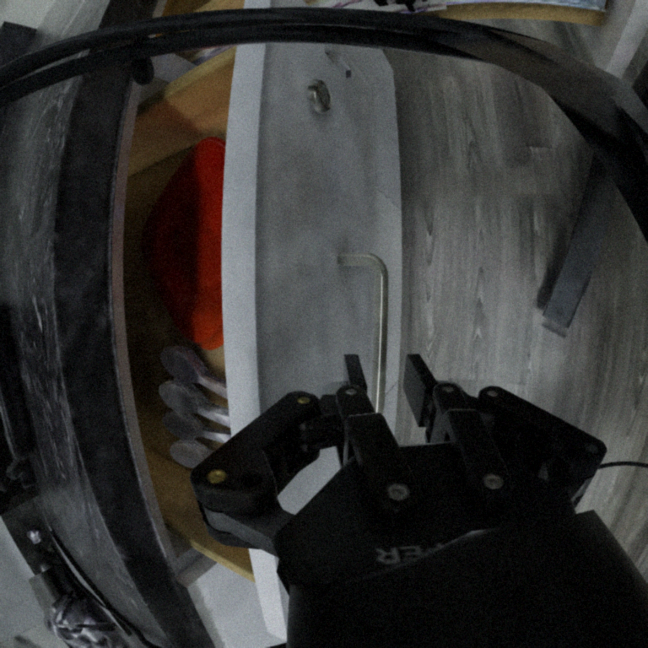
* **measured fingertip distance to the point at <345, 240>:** 8.7 cm
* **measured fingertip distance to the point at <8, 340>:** 32.1 cm
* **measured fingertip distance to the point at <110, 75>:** 23.7 cm
